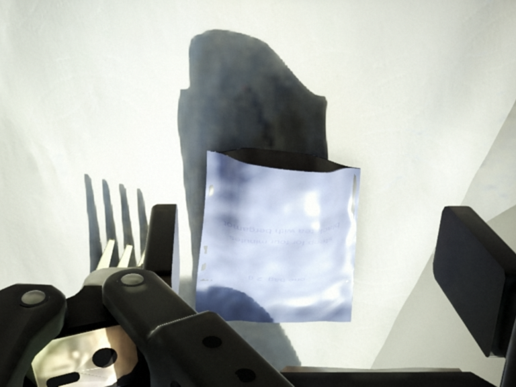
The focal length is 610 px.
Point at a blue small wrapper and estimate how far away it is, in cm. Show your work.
Pixel: (272, 263)
Edges: (202, 232), (356, 241)
Size in pixels = √((356 - 202)² + (241 - 232)²) = 154 px
Actual size ≈ 5.2 cm
Depth = focal length × actual size / size in pixels = 610 × 5.2 / 154 = 20.6 cm
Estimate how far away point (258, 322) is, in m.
0.23
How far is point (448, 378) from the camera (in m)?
0.10
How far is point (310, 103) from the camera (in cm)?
20.1
